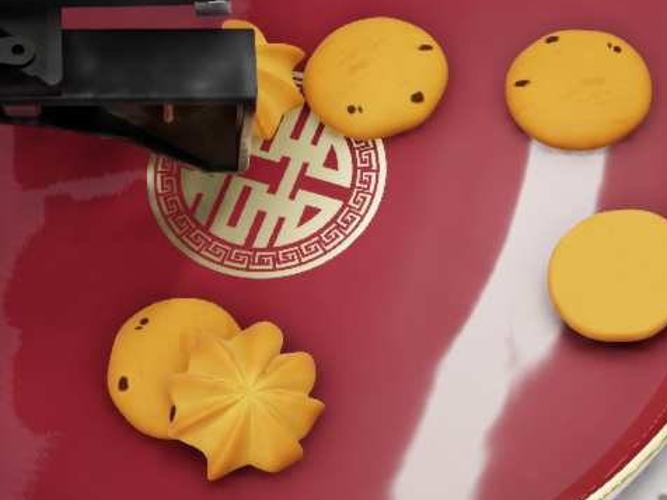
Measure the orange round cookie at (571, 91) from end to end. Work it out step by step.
Actual size ≈ 4.3 cm
Edges: (506, 91), (651, 91)
Size in the image = 651 - 506 = 145 px
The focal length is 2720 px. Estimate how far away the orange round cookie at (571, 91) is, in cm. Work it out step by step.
Depth = focal length * actual size / size in the image = 2720 * 4.3 / 145 = 80.7 cm
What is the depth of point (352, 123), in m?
0.81
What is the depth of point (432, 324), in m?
0.78
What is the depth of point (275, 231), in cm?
79.7
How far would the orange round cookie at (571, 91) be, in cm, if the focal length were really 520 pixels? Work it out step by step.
Depth = focal length * actual size / size in the image = 520 * 4.3 / 145 = 15.4 cm
